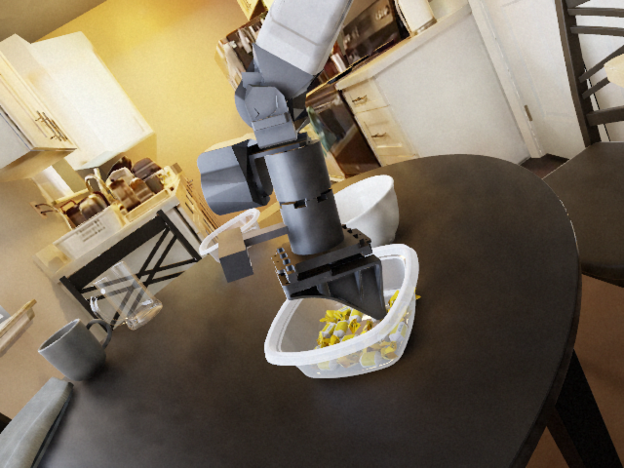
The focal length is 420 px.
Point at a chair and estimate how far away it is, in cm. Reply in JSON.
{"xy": [150, 230], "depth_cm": 164.5}
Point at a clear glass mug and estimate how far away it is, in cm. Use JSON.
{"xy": [115, 285], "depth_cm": 94.0}
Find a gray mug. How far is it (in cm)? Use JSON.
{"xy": [81, 353], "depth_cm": 83.4}
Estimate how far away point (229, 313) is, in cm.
74.9
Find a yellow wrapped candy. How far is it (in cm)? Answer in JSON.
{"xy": [340, 327], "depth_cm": 48.9}
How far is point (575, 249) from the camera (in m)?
0.408
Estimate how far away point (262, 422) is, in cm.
44.2
